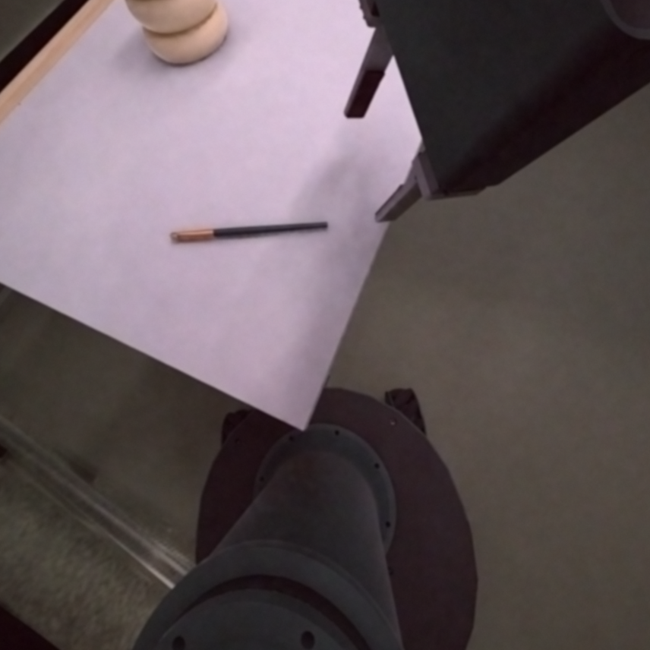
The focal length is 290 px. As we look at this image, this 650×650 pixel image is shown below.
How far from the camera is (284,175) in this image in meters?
0.272

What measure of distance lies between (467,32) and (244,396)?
23.3 centimetres

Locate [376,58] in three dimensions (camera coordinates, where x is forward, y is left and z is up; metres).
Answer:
(0.190, -0.033, 0.185)

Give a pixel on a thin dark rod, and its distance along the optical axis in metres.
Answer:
(257, 229), 0.250 metres

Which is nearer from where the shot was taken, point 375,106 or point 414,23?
point 414,23

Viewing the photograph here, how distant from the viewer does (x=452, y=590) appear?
1.666 feet

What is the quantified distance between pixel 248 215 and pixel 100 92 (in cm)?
29.0

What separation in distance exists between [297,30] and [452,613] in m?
0.848

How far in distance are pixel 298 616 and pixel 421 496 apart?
0.460m

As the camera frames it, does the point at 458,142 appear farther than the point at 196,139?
No

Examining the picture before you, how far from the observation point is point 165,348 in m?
0.233

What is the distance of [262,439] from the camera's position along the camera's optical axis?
57.5 centimetres

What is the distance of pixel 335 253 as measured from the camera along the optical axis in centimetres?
24.7

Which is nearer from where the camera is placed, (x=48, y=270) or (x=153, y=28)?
(x=48, y=270)

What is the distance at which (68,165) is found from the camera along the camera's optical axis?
0.293m

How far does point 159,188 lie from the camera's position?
0.277 metres

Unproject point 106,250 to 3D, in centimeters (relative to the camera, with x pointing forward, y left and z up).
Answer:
(26.1, 21.5, 7.5)

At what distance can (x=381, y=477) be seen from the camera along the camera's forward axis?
538mm
